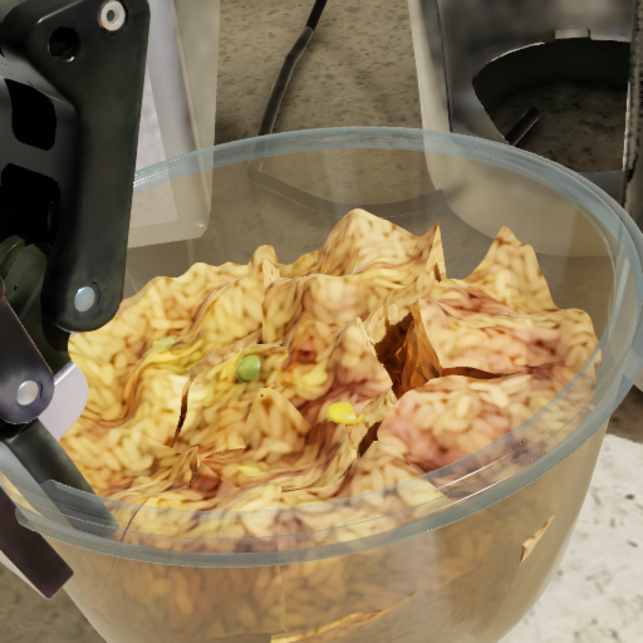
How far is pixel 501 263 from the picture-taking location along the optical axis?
0.993 feet

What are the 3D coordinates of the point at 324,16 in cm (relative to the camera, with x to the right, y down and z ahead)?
(0.2, -16.6, 66.5)

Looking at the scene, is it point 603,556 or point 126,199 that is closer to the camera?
point 126,199

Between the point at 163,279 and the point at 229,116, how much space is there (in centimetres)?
26.1

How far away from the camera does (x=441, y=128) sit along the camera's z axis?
0.468 m

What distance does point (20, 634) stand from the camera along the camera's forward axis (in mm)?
334

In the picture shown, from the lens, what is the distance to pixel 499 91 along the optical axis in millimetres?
557

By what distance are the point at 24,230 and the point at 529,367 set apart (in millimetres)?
117

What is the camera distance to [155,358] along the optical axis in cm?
30.4

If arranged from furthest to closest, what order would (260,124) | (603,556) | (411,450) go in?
(260,124) > (603,556) > (411,450)

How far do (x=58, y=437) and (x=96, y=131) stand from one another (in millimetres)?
58

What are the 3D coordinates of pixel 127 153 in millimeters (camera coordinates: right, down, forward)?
(-33, -28, 206)

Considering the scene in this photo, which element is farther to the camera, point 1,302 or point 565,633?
point 565,633

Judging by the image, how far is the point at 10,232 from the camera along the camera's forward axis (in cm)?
22.2

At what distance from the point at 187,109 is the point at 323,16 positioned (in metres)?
0.284

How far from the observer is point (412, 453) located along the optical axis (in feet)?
0.853

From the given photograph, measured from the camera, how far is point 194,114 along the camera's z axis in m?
0.416

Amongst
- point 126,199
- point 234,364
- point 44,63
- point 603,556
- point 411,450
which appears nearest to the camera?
point 44,63

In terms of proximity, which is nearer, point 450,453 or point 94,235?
point 94,235

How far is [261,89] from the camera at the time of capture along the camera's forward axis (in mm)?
599

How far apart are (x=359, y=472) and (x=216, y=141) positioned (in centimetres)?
33.2

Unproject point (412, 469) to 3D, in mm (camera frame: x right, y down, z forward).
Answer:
(19, 30, 251)

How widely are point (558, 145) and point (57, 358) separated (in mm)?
347
